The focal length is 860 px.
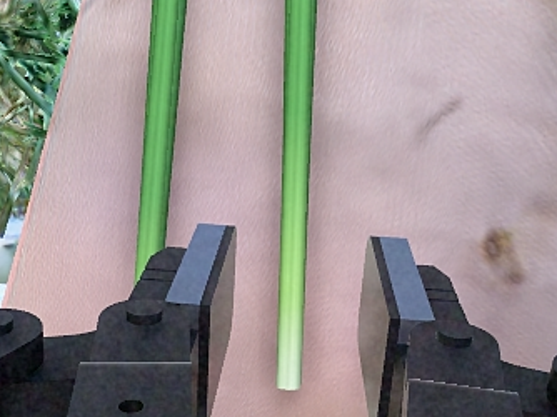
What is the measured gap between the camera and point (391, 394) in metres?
0.125

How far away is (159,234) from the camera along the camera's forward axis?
0.740 feet

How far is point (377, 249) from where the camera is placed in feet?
0.483

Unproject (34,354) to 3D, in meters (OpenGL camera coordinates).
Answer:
(-0.031, -0.018, -0.108)

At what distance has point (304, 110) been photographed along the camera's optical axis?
0.733 feet

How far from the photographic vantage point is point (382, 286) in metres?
0.132

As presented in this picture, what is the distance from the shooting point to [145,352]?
0.106 meters

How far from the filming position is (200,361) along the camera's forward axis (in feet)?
0.410

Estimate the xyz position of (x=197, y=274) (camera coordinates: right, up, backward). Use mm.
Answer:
(-12, -10, -132)

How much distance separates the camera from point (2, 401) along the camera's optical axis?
0.107m

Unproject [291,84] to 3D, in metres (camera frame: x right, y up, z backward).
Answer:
(0.003, 0.032, -0.224)

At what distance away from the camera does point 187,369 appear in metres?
0.093
